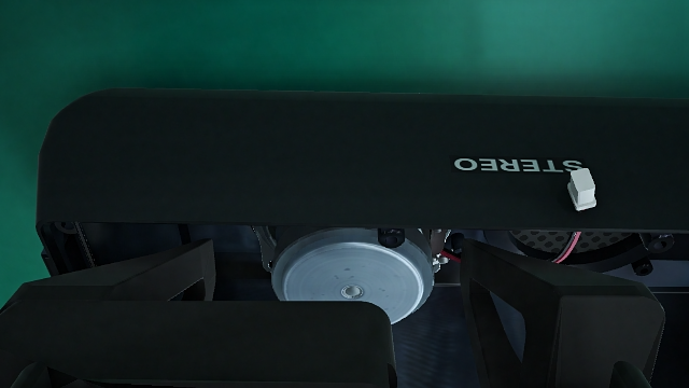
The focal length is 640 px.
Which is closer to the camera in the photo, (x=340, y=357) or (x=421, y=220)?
(x=340, y=357)

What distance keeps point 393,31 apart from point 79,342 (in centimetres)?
11.4

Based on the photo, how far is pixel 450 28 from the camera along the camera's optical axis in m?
0.176

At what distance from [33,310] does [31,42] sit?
99 millimetres

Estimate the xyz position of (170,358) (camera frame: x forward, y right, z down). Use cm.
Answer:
(10.5, -2.9, 2.7)

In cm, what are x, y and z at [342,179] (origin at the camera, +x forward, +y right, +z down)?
(14.6, 0.0, -0.3)

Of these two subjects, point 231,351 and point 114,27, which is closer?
point 231,351

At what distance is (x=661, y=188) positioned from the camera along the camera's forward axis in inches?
5.72

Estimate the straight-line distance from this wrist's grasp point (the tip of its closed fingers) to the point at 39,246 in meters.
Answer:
0.121

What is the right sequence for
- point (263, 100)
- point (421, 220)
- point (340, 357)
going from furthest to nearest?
point (263, 100) > point (421, 220) > point (340, 357)

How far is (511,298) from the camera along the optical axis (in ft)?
0.471

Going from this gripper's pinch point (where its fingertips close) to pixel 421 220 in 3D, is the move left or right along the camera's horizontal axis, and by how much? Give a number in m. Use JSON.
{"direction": "right", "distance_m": 0.019}

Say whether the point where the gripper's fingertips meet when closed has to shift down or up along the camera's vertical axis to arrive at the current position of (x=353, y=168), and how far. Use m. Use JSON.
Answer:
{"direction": "up", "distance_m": 0.026}

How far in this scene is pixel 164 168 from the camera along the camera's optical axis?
14.7 centimetres

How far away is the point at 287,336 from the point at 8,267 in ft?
0.612

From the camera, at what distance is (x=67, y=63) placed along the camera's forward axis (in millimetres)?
185

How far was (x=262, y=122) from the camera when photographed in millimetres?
160

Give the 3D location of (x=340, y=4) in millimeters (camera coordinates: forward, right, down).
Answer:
(171, -1, -51)

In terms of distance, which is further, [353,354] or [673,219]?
[673,219]

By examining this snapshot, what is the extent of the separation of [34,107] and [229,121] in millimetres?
76

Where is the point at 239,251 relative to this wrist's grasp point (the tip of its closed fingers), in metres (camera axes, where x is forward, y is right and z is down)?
(0.038, -0.036, 0.001)

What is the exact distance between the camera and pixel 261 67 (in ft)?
0.607

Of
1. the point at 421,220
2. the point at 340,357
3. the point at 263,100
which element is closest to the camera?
the point at 340,357

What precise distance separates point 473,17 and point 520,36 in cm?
1.5

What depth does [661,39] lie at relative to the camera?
177 millimetres

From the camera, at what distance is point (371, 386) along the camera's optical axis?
0.311 feet

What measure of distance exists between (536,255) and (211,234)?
4.57 inches
